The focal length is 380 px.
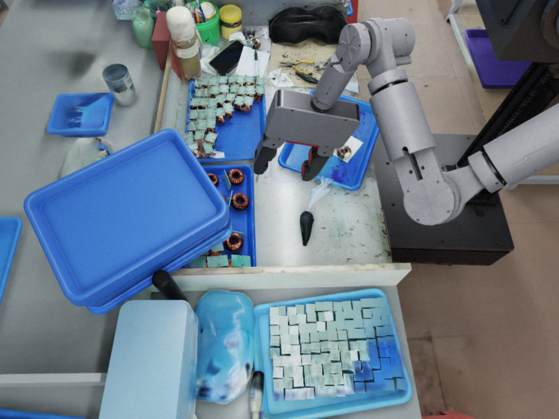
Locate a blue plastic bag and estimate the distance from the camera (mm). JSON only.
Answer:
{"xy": [232, 321], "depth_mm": 870}

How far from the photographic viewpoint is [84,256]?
74.1 centimetres

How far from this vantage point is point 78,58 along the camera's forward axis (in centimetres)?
131.6

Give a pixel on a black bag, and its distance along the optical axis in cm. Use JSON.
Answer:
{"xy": [325, 24], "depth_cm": 130.1}

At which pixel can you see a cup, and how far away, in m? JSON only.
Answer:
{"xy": [122, 82], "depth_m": 1.136}

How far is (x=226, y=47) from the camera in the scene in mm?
1322

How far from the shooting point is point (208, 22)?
1251 mm

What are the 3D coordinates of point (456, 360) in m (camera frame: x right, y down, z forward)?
(0.716, 0.609, 1.585)

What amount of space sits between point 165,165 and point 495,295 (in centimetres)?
156.2

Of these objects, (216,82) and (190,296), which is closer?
(190,296)

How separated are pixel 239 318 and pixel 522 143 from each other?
647 mm

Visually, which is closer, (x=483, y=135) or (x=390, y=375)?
(x=390, y=375)

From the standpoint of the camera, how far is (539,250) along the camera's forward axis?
5.926 feet

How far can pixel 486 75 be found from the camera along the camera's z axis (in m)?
2.211

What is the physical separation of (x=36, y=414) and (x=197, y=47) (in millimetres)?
1013

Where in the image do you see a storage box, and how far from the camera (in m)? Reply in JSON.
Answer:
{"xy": [147, 390], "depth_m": 0.659}

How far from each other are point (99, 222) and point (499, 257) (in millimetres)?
1368

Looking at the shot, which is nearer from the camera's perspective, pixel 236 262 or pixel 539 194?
pixel 236 262

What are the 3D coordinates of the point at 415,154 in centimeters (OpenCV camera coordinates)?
(20.9, -8.5, 58.1)

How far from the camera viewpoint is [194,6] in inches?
51.61

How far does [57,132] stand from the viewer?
111.1cm
